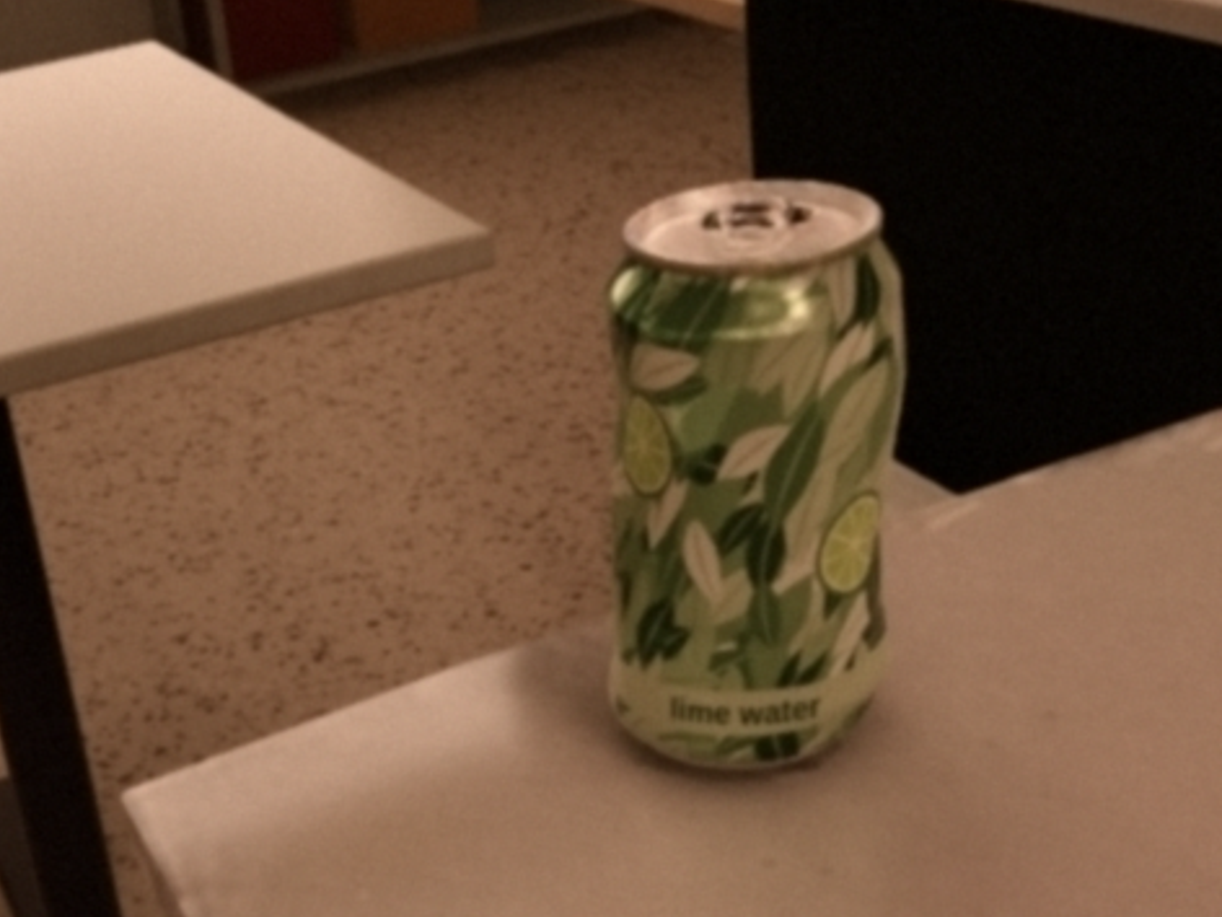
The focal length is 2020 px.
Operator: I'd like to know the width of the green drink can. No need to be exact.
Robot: Just about 2 inches.
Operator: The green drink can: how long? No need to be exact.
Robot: Somewhere around 5 inches.
